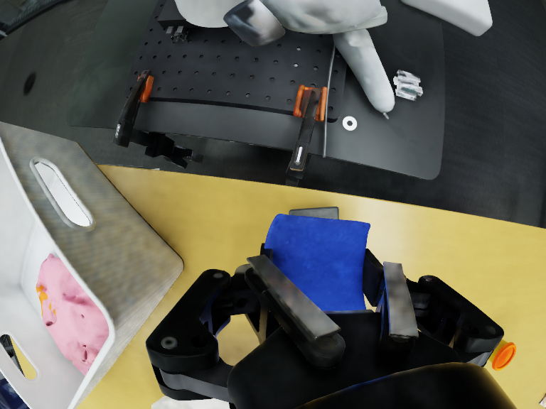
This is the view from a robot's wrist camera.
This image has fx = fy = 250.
Q: camera to the thin grey metal rod at (333, 54) distance pls
A: 10.8 inches.
Q: For this image, determine the depth of pixel (331, 361).
A: 2.5 inches.
Q: Answer this for the image: pixel (491, 274) closer to the camera than pixel (47, 246)? Reply YES or NO.
A: YES.
Q: Estimate depth: pixel (44, 312).
A: 11.1 inches.
Q: Would pixel (9, 233) be more than 4 inches from the camera in this shot? Reply YES or NO.
A: YES.
Q: Distance from pixel (47, 246) to the thin grey metal rod at (333, 54)?
A: 21.0 inches.
Q: If you measured straight from pixel (377, 341) to pixel (491, 274) with a ruler, what would you get?
A: 13.5 inches.
